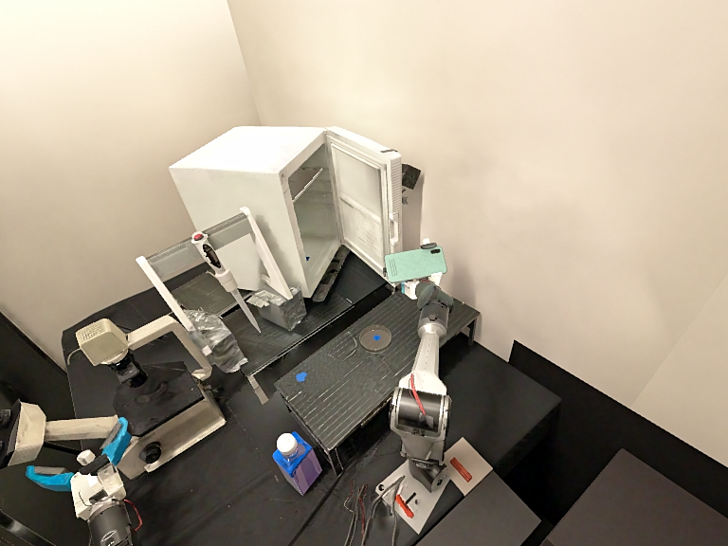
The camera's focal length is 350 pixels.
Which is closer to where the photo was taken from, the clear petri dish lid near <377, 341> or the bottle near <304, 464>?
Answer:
The bottle.
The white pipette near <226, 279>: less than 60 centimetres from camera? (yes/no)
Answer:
No.
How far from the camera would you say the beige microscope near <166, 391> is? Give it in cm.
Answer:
94.3 centimetres.
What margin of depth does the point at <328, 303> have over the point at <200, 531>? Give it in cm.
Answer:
33.2 centimetres.
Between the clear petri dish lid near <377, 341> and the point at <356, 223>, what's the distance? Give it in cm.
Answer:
41.3 centimetres.
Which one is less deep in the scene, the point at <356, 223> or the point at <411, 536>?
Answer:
The point at <411, 536>.
